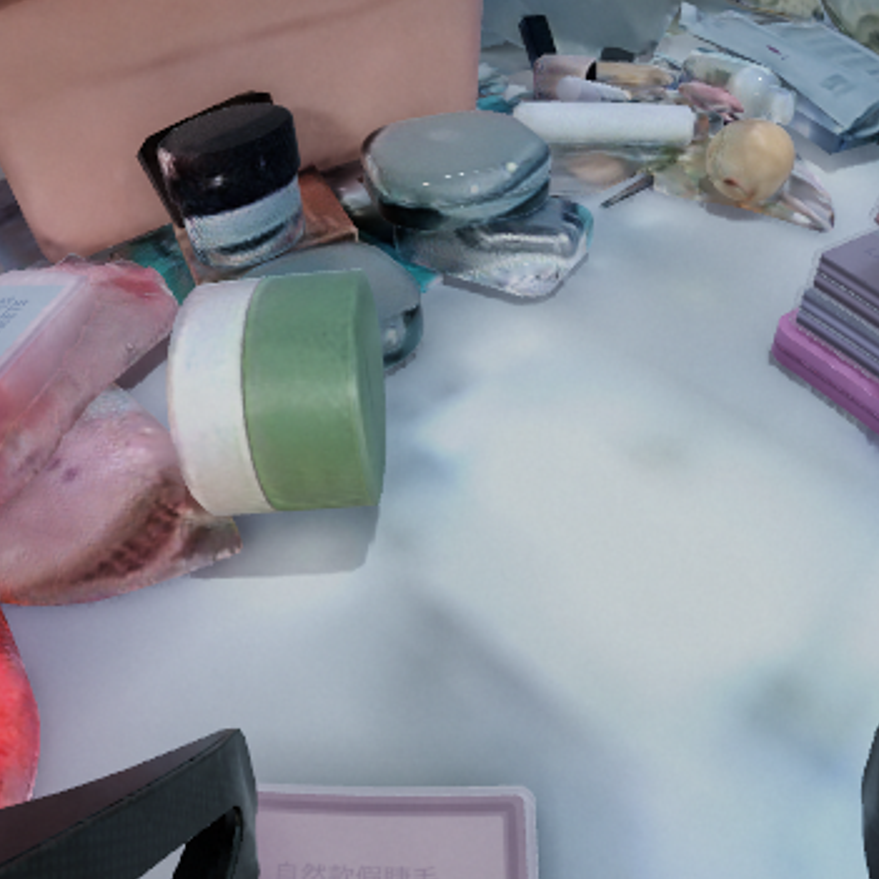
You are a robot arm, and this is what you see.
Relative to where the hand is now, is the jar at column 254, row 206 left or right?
Left
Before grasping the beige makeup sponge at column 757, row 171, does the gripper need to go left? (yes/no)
No
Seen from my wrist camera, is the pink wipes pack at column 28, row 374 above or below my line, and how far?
Up 4.3 centimetres
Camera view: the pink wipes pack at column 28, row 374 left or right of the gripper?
Left
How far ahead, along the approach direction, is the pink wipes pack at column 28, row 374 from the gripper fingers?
Around 13.1 centimetres
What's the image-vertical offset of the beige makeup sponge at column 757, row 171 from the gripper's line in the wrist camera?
Up 11.9 centimetres
